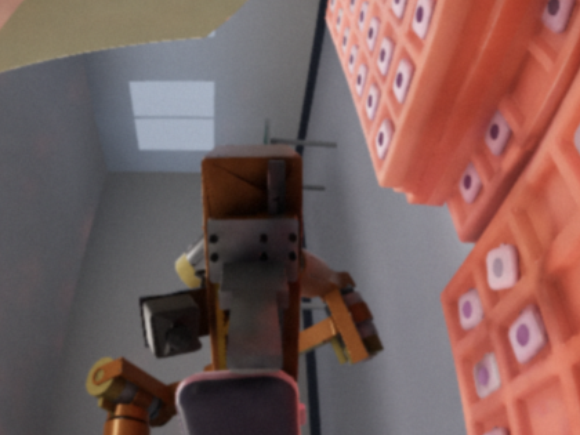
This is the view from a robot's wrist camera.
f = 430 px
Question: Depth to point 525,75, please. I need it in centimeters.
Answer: 39.4 cm.

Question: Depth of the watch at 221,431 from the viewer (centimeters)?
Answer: 11.9 cm.

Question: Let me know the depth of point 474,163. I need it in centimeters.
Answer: 48.4 cm.

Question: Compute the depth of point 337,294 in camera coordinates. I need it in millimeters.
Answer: 651 mm.

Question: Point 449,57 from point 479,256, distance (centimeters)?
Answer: 19.3 cm.

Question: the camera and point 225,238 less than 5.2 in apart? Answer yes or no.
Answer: No.

